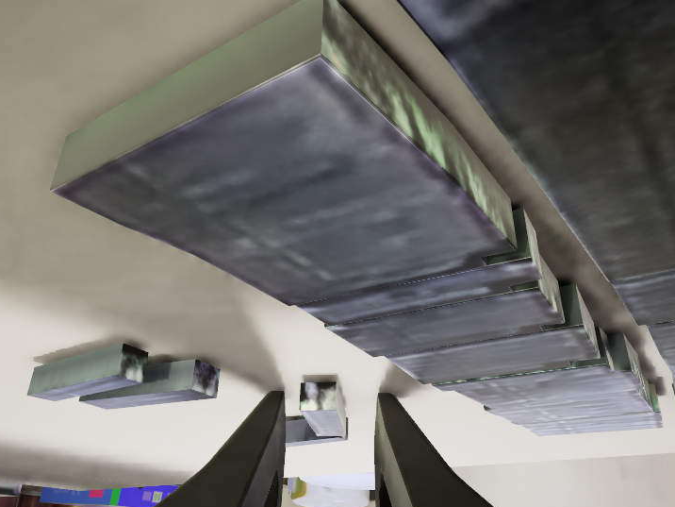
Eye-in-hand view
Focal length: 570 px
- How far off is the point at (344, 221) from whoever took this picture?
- Roughly 44 millimeters from the viewpoint.
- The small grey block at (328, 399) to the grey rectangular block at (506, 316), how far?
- It comes to 49 millimeters.
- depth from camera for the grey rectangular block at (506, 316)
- About 60 millimeters.
